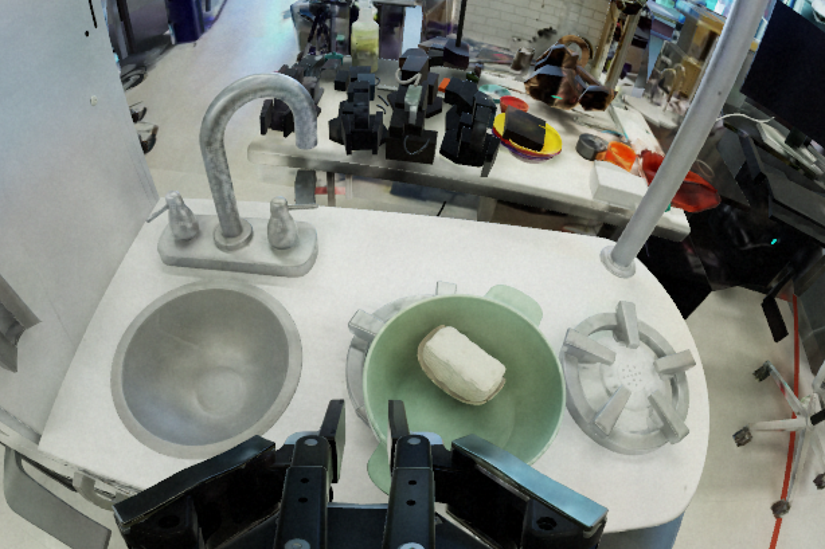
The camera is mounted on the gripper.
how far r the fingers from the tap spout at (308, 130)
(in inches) Approx. 9.6 in
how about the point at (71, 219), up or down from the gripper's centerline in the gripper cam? Up
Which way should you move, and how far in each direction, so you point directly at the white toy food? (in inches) 1.7 in right, 0.1 in up
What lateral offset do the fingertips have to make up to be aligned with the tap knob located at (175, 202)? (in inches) 6.8 in left
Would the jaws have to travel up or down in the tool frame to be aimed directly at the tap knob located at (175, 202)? Up
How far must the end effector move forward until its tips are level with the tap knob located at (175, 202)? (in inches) Approx. 6.8 in
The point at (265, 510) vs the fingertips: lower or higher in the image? Lower
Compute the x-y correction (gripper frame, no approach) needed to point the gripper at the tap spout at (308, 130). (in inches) 2.1 in left, 6.4 in up
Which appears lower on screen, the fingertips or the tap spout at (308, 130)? The fingertips
